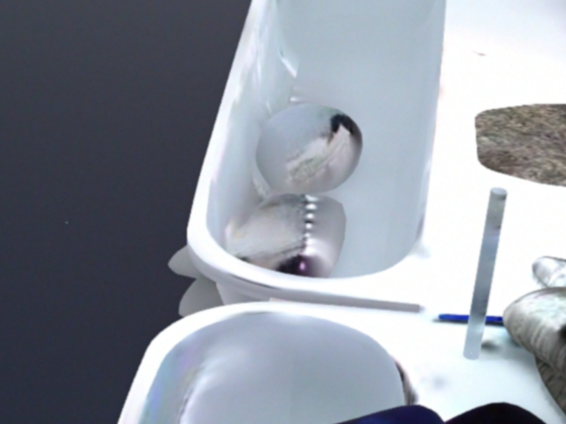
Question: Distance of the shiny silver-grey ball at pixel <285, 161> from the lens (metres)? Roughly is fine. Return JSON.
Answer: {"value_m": 2.7}

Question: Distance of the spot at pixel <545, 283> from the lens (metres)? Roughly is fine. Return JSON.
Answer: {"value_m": 2.3}

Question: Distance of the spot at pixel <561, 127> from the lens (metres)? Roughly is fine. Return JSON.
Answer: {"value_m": 2.7}

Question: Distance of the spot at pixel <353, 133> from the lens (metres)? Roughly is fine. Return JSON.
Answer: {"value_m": 2.8}

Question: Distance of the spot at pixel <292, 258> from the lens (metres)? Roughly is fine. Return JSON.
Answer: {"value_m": 2.5}

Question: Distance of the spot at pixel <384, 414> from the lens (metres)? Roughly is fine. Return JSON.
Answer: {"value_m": 1.9}

